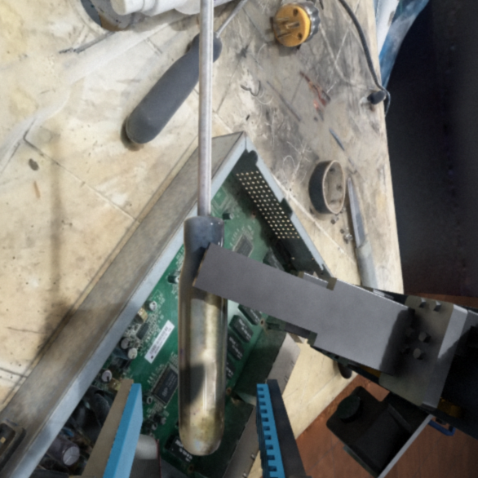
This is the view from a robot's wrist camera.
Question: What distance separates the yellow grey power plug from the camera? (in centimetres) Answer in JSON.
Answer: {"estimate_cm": 39.5}

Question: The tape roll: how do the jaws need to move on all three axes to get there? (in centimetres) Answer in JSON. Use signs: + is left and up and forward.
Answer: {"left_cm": -10.9, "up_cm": 3.7, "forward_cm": 30.9}

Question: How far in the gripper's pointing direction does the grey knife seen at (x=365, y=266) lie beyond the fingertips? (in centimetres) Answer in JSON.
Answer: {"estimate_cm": 35.4}

